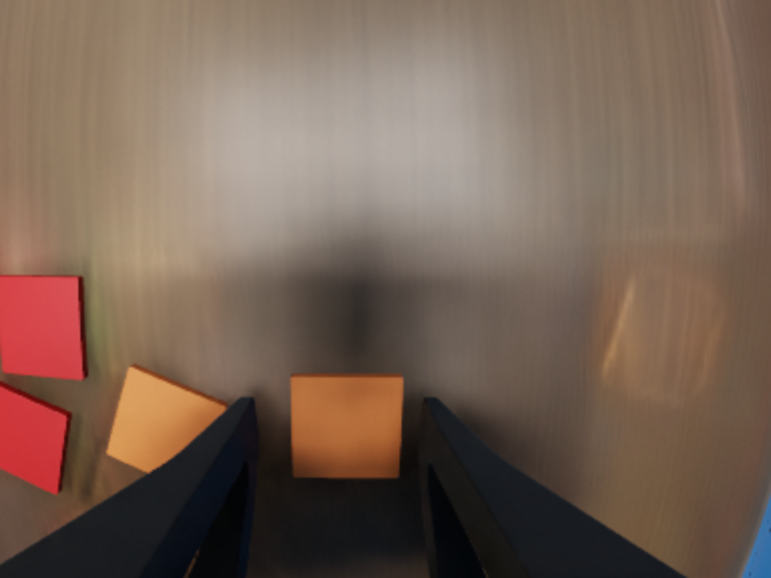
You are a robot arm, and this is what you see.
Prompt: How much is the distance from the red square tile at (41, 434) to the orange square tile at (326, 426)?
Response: The distance is about 3.0 inches.

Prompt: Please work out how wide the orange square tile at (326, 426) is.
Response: 1.0 inches or so.

